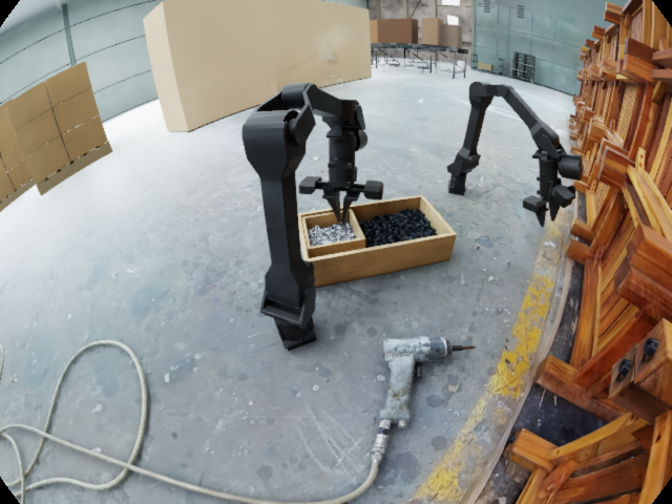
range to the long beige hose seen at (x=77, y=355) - 472 millimeters.
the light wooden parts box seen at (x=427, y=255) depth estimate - 645 millimeters.
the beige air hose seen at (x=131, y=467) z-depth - 292 millimeters.
